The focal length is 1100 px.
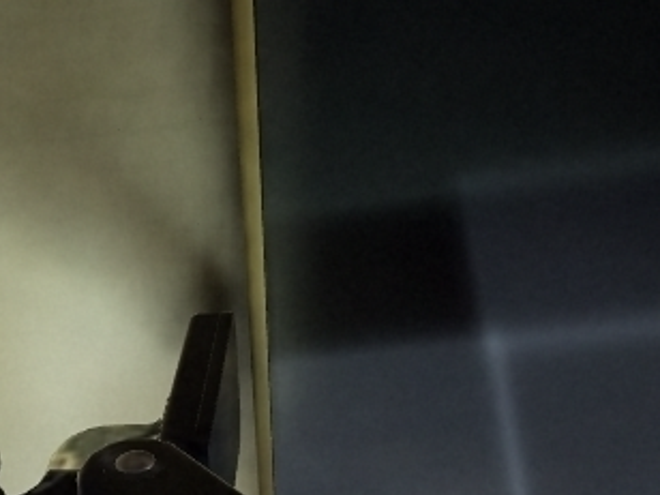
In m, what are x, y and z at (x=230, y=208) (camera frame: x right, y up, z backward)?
(-0.014, 0.005, -0.150)

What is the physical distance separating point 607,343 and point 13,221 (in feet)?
0.273

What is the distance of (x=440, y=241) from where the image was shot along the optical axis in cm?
14.1

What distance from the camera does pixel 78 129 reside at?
0.467 ft

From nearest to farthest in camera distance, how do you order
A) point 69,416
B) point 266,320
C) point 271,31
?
point 271,31 → point 266,320 → point 69,416

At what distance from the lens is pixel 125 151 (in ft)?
0.474

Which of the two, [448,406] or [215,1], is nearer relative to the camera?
[215,1]

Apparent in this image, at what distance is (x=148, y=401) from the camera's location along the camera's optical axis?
17.2cm

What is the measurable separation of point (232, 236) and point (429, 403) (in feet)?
0.123

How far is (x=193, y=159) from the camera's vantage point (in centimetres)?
14.5

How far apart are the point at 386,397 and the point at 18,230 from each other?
0.057m

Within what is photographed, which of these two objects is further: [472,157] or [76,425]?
[76,425]

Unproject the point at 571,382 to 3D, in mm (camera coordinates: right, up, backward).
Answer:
(34, -19, -156)

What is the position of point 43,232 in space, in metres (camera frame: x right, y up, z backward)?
(-0.040, 0.002, -0.152)

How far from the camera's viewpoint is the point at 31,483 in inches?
7.22

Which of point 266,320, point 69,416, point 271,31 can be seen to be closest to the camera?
point 271,31

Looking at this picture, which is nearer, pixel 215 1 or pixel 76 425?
pixel 215 1

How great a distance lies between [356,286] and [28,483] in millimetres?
75

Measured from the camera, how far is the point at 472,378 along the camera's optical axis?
15.6 cm

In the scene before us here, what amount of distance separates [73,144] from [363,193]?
0.127 feet

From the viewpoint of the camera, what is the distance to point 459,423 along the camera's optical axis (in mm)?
161

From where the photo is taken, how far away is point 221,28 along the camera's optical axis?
13.4 centimetres

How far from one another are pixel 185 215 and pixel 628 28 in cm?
6.2
